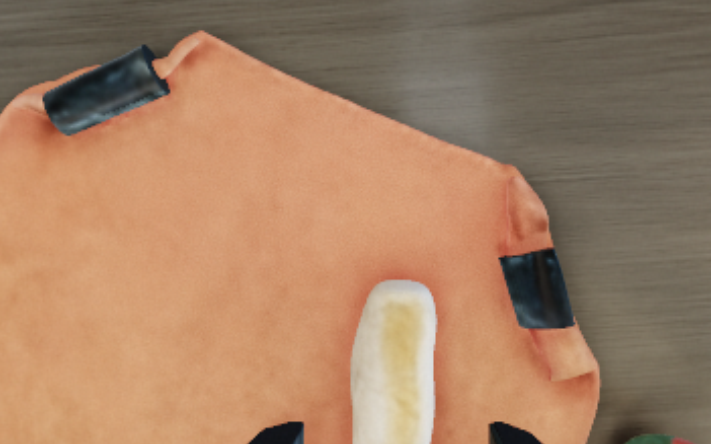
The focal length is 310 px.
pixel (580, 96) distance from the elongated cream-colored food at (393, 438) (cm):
16.5
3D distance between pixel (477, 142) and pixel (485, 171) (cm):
1.5
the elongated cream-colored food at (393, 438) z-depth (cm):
11.8
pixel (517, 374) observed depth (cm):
13.0
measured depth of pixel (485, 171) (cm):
12.9
